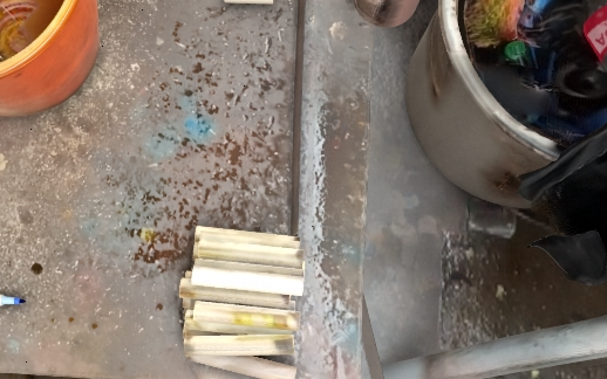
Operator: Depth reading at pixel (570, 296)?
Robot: About 1821 mm.
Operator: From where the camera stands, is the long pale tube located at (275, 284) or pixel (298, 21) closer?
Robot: The long pale tube located at (275, 284).
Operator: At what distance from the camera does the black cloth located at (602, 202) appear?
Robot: About 1361 mm.
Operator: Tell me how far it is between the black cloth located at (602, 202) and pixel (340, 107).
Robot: About 530 mm.
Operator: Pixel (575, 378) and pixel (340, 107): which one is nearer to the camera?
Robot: Pixel (340, 107).
